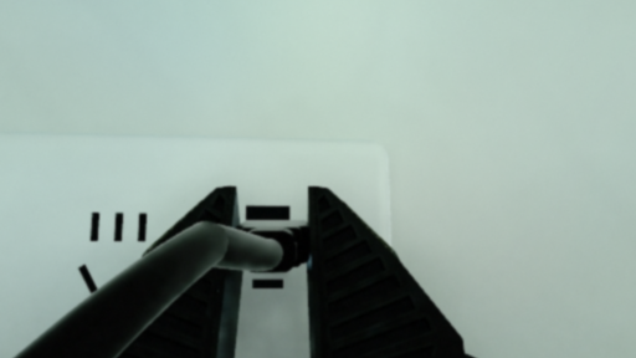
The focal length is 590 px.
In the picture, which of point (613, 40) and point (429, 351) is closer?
point (429, 351)

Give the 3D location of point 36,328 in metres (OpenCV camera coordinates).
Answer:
(-0.074, 0.039, 0.153)

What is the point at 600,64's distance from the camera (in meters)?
0.19

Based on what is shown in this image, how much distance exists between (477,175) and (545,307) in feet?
0.14

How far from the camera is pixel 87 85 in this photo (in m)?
0.17

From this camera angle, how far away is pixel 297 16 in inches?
7.18

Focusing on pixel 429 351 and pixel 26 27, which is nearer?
pixel 429 351

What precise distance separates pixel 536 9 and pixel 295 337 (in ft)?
0.42

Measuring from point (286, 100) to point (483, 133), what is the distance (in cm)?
6.1

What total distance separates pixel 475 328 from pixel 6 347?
128mm

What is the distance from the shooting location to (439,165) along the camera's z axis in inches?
7.05

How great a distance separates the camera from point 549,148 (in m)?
0.18

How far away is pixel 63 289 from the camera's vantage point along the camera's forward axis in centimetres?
15.6

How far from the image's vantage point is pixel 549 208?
0.18 m

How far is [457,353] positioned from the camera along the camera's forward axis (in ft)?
0.33

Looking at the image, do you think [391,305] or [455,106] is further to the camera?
[455,106]

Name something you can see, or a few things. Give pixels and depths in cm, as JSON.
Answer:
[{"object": "black usb cable", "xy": [124, 317], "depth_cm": 4.6}]

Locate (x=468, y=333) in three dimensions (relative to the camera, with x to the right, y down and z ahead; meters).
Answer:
(0.043, 0.044, 0.171)
